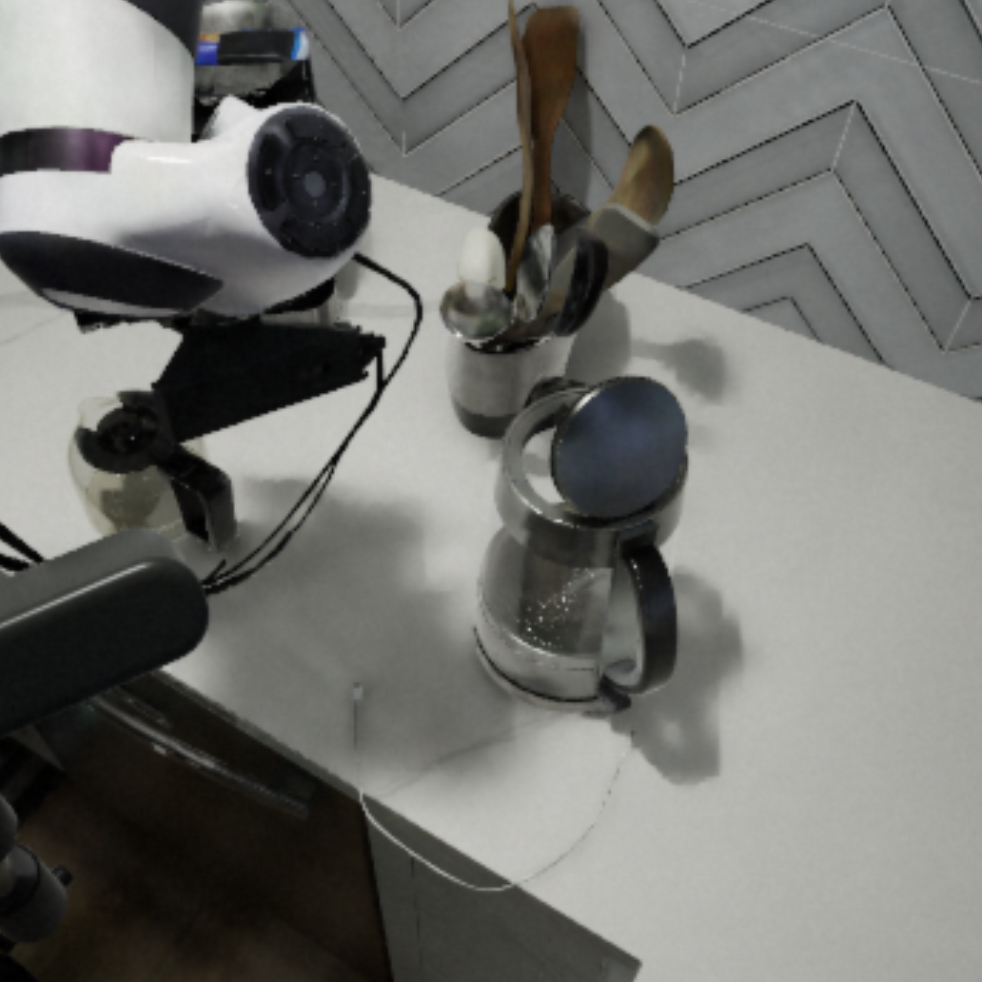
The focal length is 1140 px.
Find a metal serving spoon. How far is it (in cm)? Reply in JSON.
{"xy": [483, 306], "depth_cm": 88.6}
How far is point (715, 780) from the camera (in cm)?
89.5
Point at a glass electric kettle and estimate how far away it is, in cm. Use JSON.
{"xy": [540, 583], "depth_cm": 80.6}
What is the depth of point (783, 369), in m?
1.119
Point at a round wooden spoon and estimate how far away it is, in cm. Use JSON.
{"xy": [649, 178], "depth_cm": 88.8}
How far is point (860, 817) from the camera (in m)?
0.871
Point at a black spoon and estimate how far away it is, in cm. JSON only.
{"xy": [598, 269], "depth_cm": 76.7}
